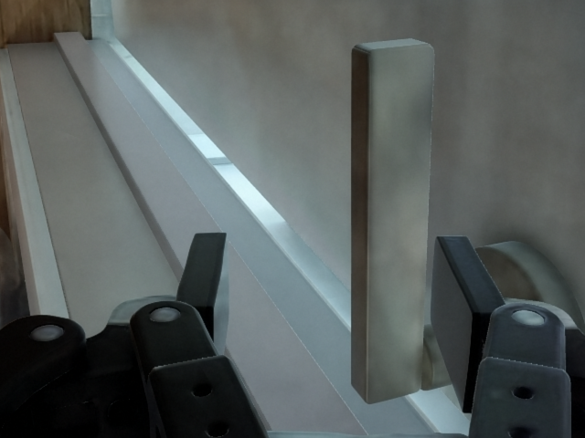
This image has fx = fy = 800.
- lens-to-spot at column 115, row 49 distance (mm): 1087
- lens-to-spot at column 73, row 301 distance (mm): 429
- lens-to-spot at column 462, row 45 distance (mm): 295
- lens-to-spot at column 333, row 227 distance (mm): 447
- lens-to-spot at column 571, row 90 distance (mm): 243
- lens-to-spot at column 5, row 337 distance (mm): 125
